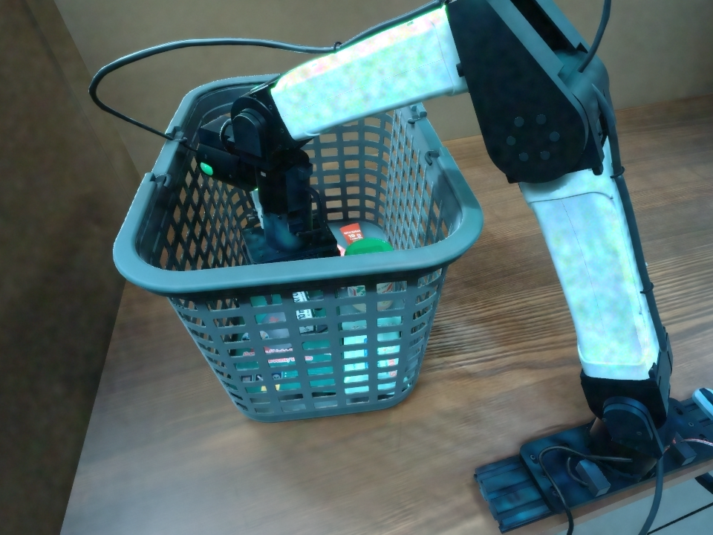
1. Which of the grey plastic basket at 233,285 and the spot at pixel 35,171 is at the greater distance from the camera?
My answer is the spot at pixel 35,171.
2. For this image, determine the depth of the spot at pixel 200,27. No need to be exact.
Around 81cm.
3. Is the spot at pixel 396,533 less than 20cm from the camera? (yes/no)
no
4. Tell me the distance between the camera and the spot at pixel 254,162. No need to be exact.
Maybe 45cm.
5. Distance, the grey plastic basket at 233,285 to the spot at pixel 458,513? No need to be exact.
Approximately 33cm.
